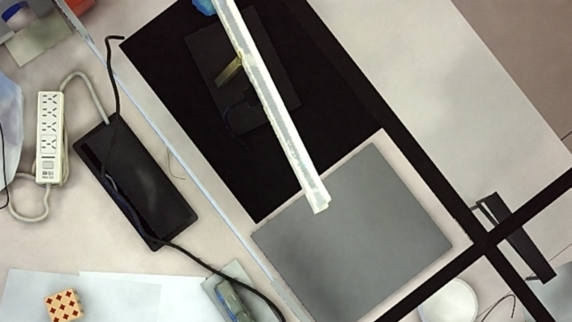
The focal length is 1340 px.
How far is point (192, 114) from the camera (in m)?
2.596
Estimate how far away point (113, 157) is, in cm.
257.7
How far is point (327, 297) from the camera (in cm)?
257.1
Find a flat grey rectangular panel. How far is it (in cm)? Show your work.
Pixel: (365, 254)
Endpoints: (290, 288), (412, 194)
Size in the image = √((412 - 290)² + (288 - 194)²) = 154 px
Real size ≈ 29.6 cm
Depth = focal length · real size / size in the image = 1340 · 29.6 / 154 = 257.6 cm
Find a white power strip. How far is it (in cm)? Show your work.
Pixel: (54, 156)
Endpoints: (48, 187), (50, 91)
Size in the image = √((50 - 48)² + (187 - 91)²) = 96 px
Real size ≈ 18.3 cm
Depth = focal length · real size / size in the image = 1340 · 18.3 / 96 = 255.4 cm
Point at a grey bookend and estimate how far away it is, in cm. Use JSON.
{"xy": [23, 41], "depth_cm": 260.3}
